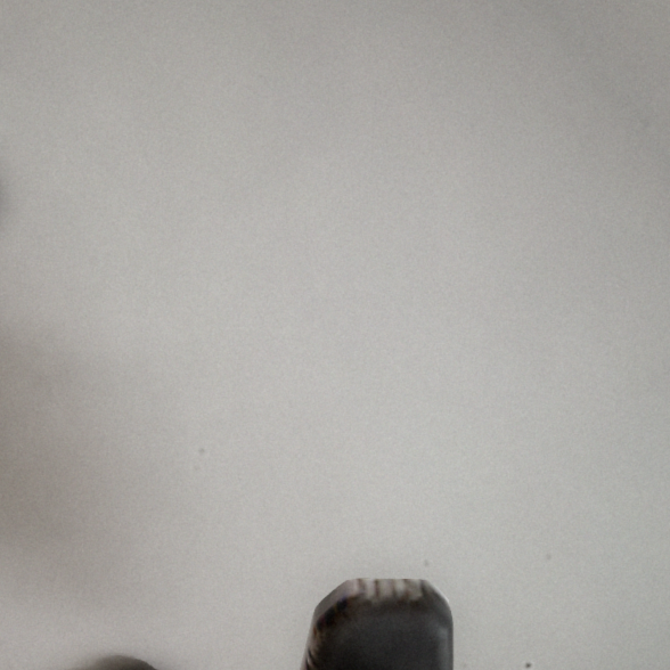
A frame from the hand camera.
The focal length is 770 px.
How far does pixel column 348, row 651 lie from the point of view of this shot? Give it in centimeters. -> 9.1 cm
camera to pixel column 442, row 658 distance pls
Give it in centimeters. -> 9.2 cm
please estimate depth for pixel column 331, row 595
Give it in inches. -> 3.8 in
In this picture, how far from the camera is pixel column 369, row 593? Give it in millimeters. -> 93 mm
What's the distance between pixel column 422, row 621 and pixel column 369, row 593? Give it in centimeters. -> 0.7 cm
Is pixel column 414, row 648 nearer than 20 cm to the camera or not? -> yes
